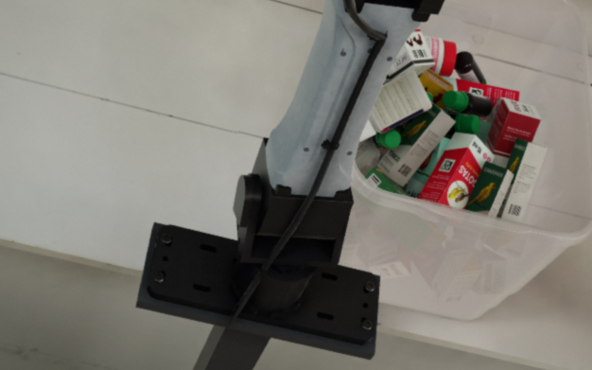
Figure out whether the surface at (187,262) or the white bottle near (393,112) is nearer the camera.
a) the white bottle near (393,112)
b) the surface at (187,262)
b
Estimate the real-world distance between the white bottle near (393,112) and the surface at (348,9).
a) 524 mm
b) 1091 mm
c) 756 mm
d) 1575 mm
a
In three-dimensional space, how far apart are the surface at (235,326) and the slim green white carton near (412,137)?
a) 174 mm
b) 361 mm
b
